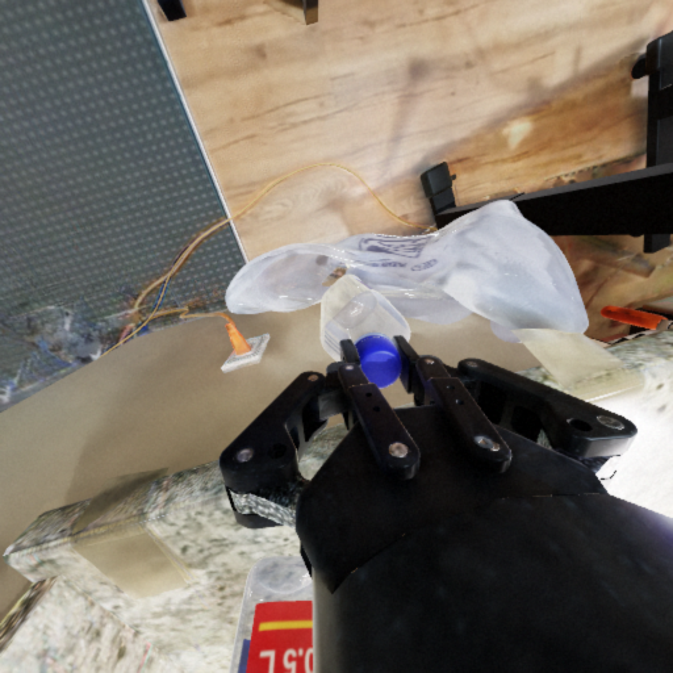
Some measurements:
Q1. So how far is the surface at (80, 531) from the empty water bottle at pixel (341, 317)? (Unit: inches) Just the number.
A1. 8.7

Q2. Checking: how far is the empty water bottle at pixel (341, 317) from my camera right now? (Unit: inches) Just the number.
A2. 7.2

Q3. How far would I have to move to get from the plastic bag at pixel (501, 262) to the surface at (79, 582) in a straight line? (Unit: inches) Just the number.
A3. 16.6

